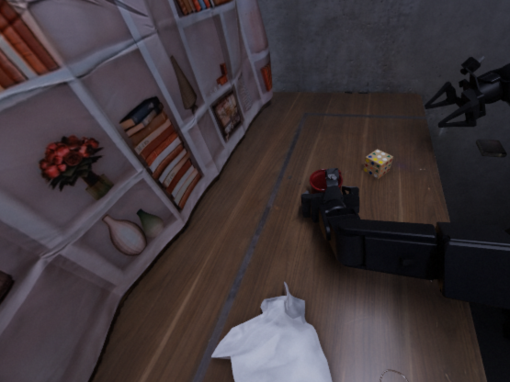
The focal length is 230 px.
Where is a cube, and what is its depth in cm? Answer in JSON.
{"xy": [377, 166], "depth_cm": 68.0}
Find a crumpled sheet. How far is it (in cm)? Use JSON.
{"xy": [261, 352], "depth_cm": 40.0}
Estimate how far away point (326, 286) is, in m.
0.500
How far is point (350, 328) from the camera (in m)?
0.441
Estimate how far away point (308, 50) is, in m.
1.063
